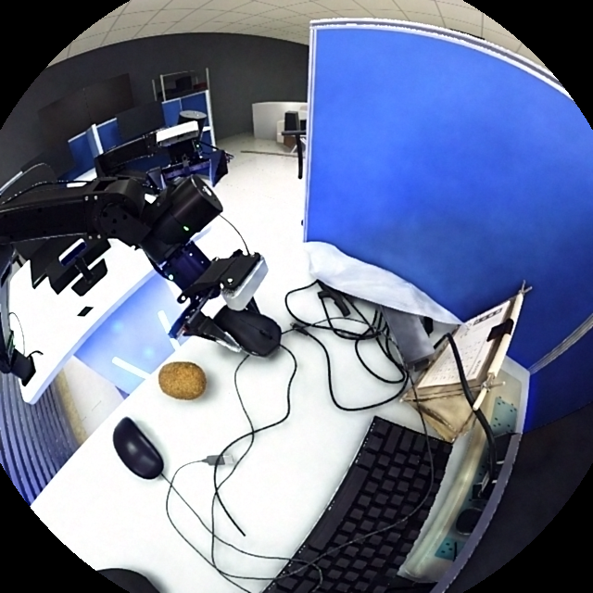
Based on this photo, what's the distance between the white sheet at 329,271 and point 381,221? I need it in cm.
13.4 cm.
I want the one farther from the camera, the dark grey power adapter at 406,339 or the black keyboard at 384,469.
The dark grey power adapter.
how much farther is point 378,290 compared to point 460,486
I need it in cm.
19.9 cm.
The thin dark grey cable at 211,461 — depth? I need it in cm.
23.7 cm.
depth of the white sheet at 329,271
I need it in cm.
43.9 cm.
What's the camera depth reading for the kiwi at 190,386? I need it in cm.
26.8 cm.
